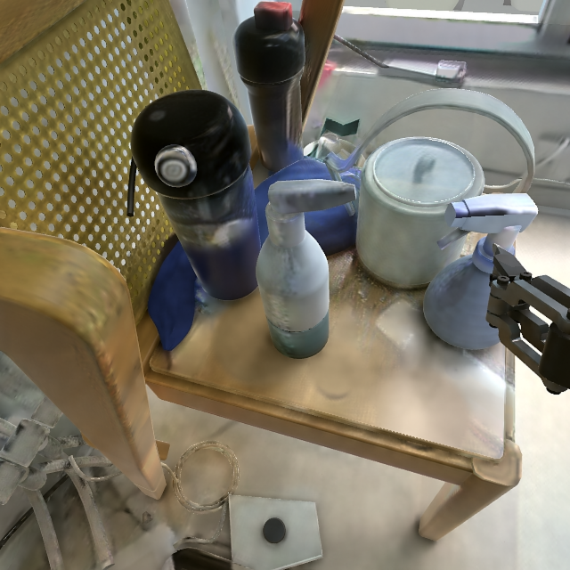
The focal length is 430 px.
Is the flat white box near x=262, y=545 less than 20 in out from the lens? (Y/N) N
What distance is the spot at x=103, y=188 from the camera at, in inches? approx. 17.4 in
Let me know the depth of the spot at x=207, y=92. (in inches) approx. 14.5 in
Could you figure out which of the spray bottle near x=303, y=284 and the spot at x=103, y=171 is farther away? the spot at x=103, y=171
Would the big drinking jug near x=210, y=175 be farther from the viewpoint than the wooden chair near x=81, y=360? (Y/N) Y
